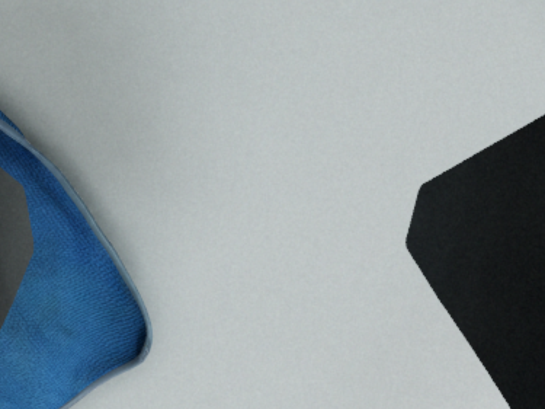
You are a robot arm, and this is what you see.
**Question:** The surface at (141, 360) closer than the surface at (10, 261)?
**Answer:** No

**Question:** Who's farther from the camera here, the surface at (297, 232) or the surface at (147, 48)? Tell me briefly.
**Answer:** the surface at (297, 232)

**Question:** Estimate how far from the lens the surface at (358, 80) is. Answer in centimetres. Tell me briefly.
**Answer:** Roughly 24.9 cm from the viewpoint.

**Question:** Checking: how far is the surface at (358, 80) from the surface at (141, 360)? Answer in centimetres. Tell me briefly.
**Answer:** About 17.4 cm.

